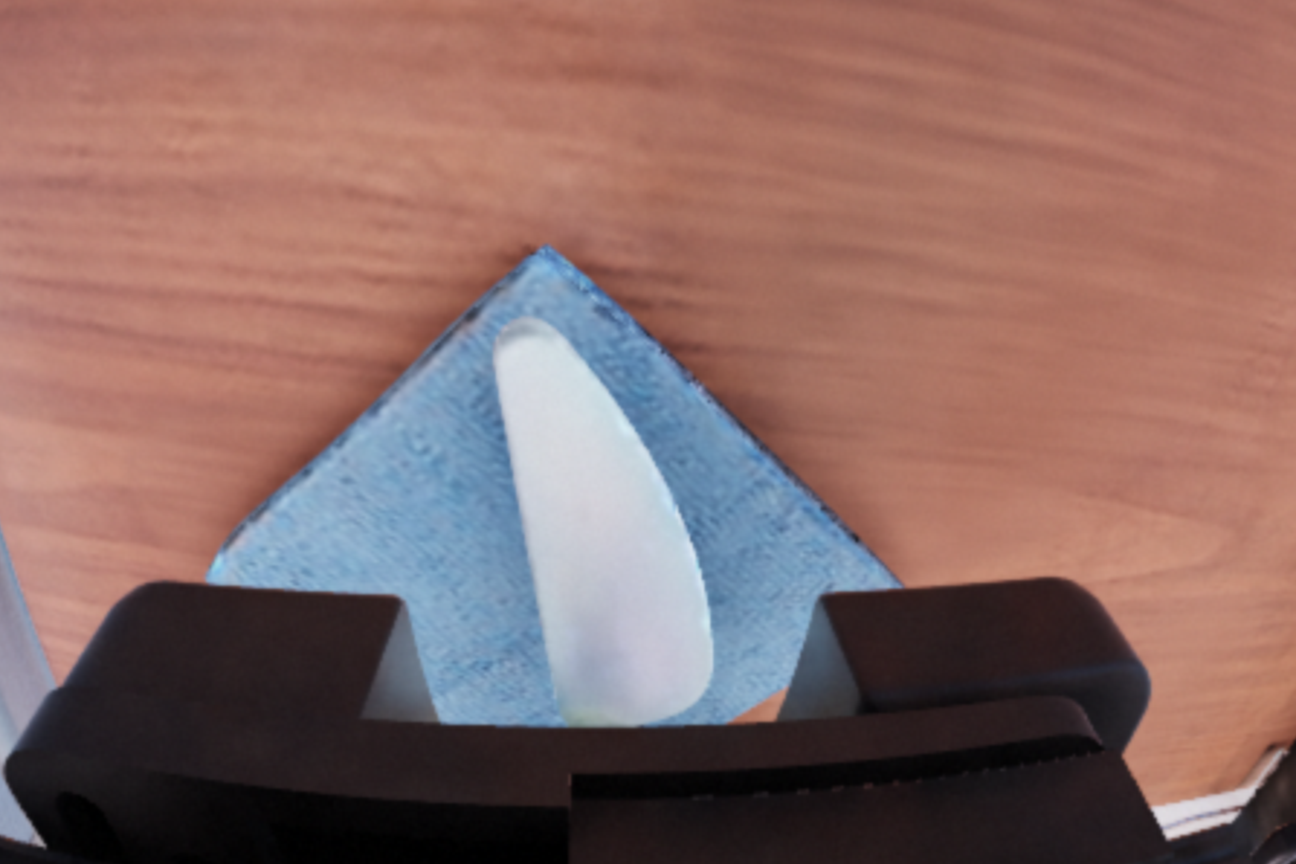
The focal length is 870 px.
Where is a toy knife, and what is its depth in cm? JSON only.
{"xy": [659, 642], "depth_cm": 13.3}
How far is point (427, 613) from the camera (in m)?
0.168
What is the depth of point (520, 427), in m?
0.119
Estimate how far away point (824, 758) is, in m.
0.037
